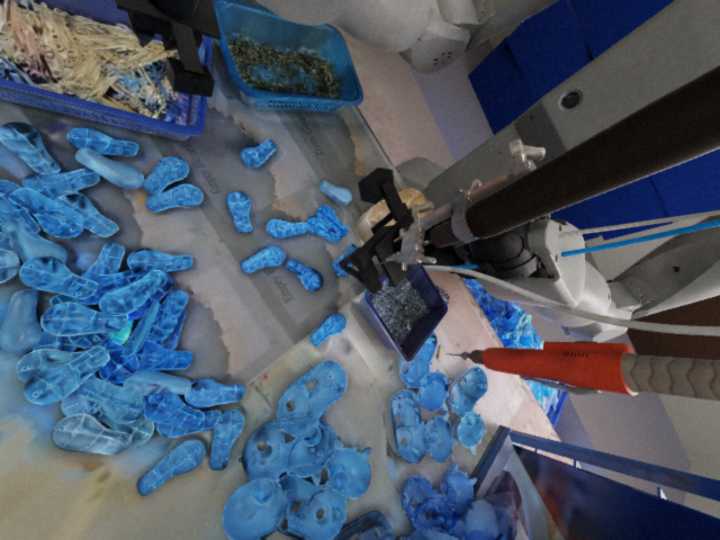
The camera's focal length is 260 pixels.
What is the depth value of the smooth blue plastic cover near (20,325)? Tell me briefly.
Depth: 29.3 centimeters.
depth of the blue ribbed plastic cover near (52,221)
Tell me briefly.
Close to 33.1 centimeters.
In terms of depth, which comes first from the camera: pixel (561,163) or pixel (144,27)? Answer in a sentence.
Pretty sure it's pixel (561,163).
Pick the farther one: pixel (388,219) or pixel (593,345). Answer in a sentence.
Pixel (388,219), it's more distant.
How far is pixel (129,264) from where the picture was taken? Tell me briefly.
35.6 centimeters from the camera.
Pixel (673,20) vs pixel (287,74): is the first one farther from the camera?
nope
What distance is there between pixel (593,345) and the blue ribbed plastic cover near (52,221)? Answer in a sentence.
I get 64.6 centimeters.
